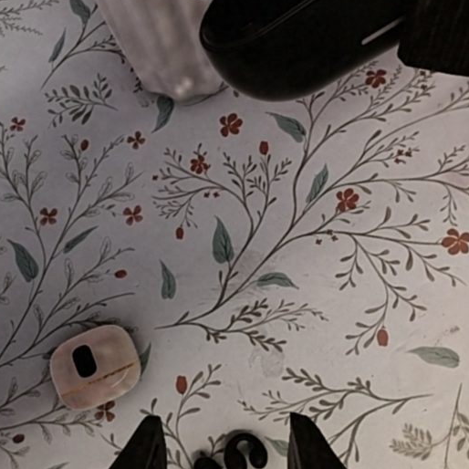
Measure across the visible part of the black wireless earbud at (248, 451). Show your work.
Physical size: about 2.6 cm
Edge pixels: (224, 462), (263, 445)
Size in pixels = sqrt((263 - 224)^2 + (462 - 445)^2) = 43 px
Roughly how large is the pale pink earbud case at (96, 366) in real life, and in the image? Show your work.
Physical size: about 5.3 cm
Edge pixels: (54, 384), (135, 350)
Size in pixels = sqrt((135 - 54)^2 + (384 - 350)^2) = 88 px
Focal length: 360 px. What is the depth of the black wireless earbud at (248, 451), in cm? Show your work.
Distance = focal length * physical size / size in pixels = 360 * 2.6 / 43 = 21.8 cm
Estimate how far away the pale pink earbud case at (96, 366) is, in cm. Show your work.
Distance = focal length * physical size / size in pixels = 360 * 5.3 / 88 = 21.7 cm
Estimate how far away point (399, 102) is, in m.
0.24
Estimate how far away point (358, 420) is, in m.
0.22
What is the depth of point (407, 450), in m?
0.22
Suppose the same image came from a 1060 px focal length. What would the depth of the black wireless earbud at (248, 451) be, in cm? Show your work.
Distance = focal length * physical size / size in pixels = 1060 * 2.6 / 43 = 64.1 cm
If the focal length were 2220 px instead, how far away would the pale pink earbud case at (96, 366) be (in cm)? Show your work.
Distance = focal length * physical size / size in pixels = 2220 * 5.3 / 88 = 133.7 cm
